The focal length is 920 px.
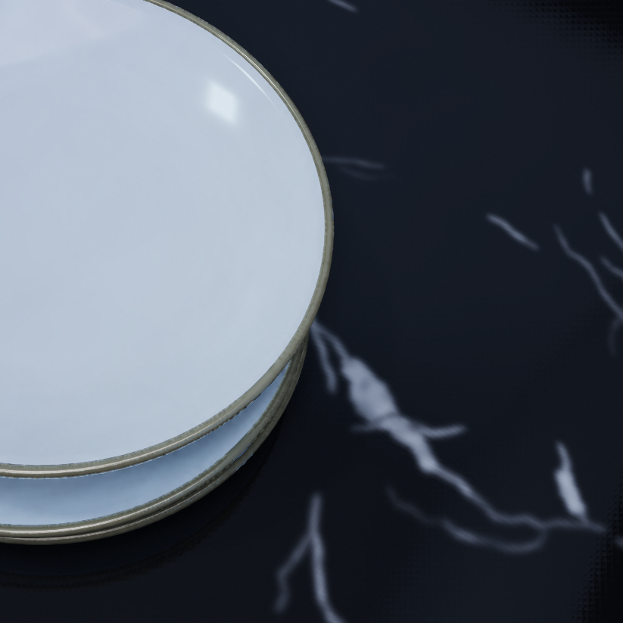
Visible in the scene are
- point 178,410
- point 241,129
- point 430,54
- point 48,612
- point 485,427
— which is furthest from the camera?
point 430,54

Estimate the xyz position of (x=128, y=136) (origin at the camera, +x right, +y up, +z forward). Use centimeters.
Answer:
(-5.1, 4.9, 25.8)

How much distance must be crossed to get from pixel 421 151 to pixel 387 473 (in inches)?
4.93

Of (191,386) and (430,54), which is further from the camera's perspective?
(430,54)

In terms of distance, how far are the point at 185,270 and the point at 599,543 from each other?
0.147 metres

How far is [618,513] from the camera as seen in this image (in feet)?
0.920

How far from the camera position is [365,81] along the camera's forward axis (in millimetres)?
350

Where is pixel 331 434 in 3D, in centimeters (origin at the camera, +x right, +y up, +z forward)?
(0.6, -3.7, 27.7)

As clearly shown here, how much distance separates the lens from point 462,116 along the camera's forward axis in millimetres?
350

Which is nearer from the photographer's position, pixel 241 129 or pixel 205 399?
pixel 205 399

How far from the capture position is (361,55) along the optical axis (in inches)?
14.03

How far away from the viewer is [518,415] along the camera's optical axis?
291 millimetres

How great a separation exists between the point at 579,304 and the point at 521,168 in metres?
0.058

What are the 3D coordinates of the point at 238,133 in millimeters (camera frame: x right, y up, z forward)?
(-20, 50, 260)

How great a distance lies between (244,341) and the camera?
231mm

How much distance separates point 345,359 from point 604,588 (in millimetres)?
102

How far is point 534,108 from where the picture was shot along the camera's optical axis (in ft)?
1.173

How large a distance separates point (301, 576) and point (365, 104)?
0.177m

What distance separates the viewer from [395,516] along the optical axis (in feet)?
0.880

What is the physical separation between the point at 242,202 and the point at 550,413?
0.121 m

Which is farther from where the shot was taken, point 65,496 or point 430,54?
point 430,54

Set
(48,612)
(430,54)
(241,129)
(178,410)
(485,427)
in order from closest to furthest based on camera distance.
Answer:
(178,410) → (48,612) → (241,129) → (485,427) → (430,54)

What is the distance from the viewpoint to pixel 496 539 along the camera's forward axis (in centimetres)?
27.0
